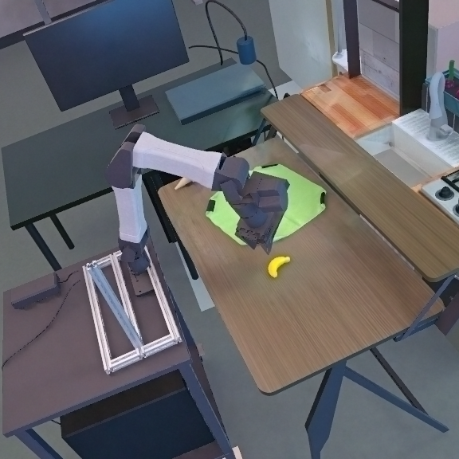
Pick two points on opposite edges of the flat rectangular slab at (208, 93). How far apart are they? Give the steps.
Real size ≈ 36.3 cm
Edge pixels: (173, 108), (257, 75)
Apparent size = sqrt((257 - 173)^2 + (108 - 75)^2) = 90 px
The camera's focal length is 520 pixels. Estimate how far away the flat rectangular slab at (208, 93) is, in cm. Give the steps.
Depth = focal length * real size / apparent size = 520 * 36.3 / 90 = 209.7 cm
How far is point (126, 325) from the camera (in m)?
1.196
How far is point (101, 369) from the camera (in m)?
1.262
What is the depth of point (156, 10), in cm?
195.8
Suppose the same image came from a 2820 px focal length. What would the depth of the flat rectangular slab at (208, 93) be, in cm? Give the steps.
Depth = focal length * real size / apparent size = 2820 * 36.3 / 90 = 1137.4 cm
